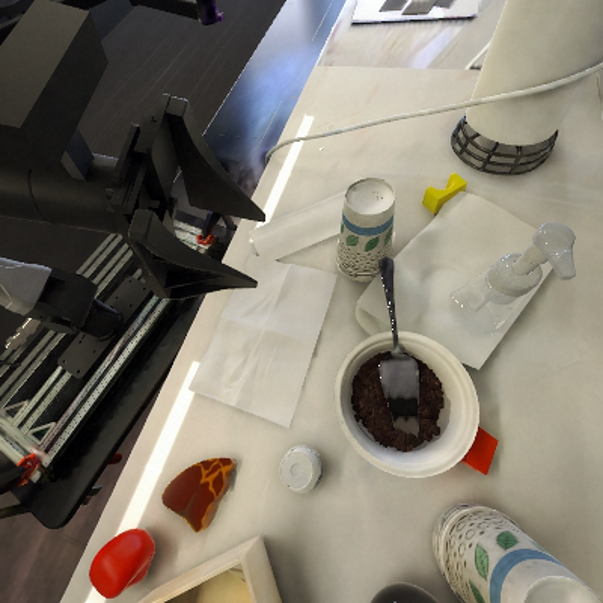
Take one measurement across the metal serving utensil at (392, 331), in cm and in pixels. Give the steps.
Real span ≈ 21.0 cm
Opposite edges: (380, 259), (409, 432)
Apparent span = √((409 - 380)² + (432 - 259)²) = 175 px
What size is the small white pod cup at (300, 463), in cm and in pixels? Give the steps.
Real span ≈ 5.4 cm
Opposite edges: (300, 445), (300, 492)
Apparent span = 492 - 445 = 47 px
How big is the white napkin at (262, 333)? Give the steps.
Real span ≈ 23.3 cm
Opposite edges: (238, 408), (286, 263)
Apparent span = √((286 - 238)² + (408 - 263)²) = 153 px
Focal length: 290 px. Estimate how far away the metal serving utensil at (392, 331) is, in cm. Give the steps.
Depth = focal length × real span / apparent span = 290 × 21.0 / 175 = 34.8 cm
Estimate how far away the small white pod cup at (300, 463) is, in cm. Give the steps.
Depth = focal length × real span / apparent span = 290 × 5.4 / 47 = 33.3 cm
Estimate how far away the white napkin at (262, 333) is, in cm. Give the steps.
Depth = focal length × real span / apparent span = 290 × 23.3 / 153 = 44.2 cm
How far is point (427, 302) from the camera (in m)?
0.420
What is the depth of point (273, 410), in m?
0.385
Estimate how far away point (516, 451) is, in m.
0.335
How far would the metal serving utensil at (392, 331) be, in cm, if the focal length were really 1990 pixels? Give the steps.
Depth = focal length × real span / apparent span = 1990 × 21.0 / 175 = 238.8 cm
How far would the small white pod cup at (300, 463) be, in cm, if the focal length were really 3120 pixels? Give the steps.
Depth = focal length × real span / apparent span = 3120 × 5.4 / 47 = 358.5 cm
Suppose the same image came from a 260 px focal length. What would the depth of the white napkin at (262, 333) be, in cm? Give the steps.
Depth = focal length × real span / apparent span = 260 × 23.3 / 153 = 39.6 cm
